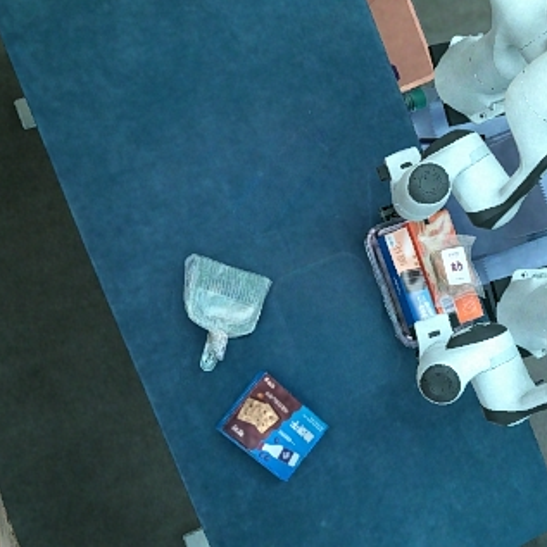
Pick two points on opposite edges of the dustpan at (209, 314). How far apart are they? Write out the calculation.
True size ~ 13.3 cm
Endpoints: (184, 306), (253, 329)
Size in pixels = sqrt((253 - 184)**2 + (329 - 306)**2) = 73 px
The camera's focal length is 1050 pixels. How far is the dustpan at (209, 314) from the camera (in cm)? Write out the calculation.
Depth = focal length * true size / size in pixels = 1050 * 13.3 / 73 = 191.3 cm
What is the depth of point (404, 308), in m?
2.053
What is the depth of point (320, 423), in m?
1.961
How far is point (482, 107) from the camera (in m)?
2.112
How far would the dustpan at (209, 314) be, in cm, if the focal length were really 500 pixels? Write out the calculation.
Depth = focal length * true size / size in pixels = 500 * 13.3 / 73 = 91.1 cm
